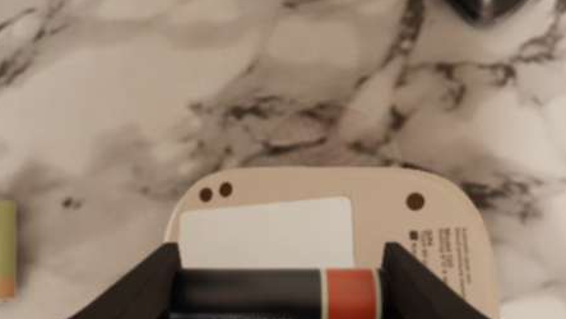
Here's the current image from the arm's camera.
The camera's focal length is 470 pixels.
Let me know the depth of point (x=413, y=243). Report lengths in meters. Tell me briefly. Along the camera's viewing axis, point (x=413, y=243) is 0.147 m out.
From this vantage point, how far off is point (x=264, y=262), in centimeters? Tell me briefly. Looking through the camera, point (x=264, y=262) is about 16.7 cm away.
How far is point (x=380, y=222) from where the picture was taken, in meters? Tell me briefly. Point (x=380, y=222) lies at roughly 0.153 m from the camera.
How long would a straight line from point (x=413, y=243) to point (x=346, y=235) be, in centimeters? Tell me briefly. In the real scene, point (x=413, y=243) and point (x=346, y=235) are separated by 2.3 cm, point to point.
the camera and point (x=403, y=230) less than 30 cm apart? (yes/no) yes
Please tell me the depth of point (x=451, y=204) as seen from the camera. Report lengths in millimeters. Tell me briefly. Point (x=451, y=204) sits 145 mm from the camera.
